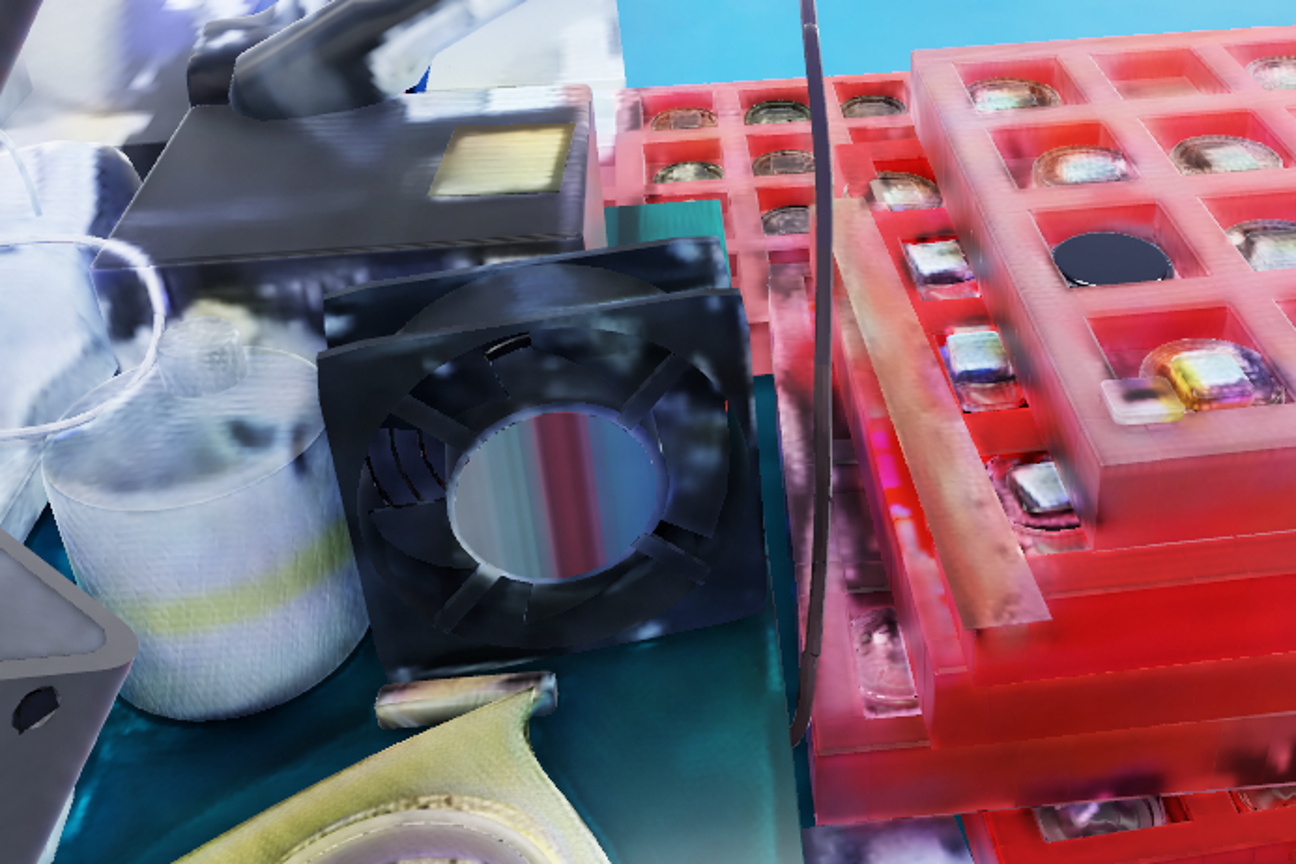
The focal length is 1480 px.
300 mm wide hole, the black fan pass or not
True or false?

true

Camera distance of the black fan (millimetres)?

Depth: 443 mm.

